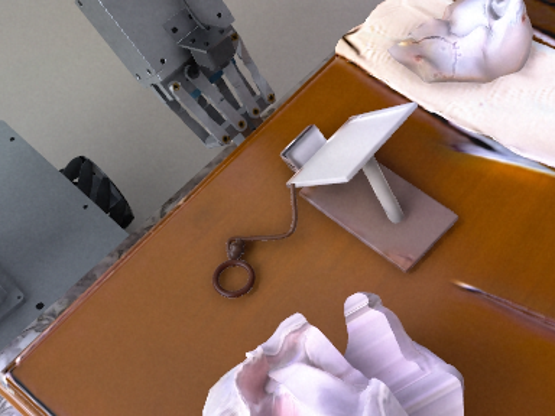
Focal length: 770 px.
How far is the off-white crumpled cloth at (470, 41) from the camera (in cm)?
56.7
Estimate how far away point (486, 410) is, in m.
0.44
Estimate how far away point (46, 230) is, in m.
1.31
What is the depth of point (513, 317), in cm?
47.3
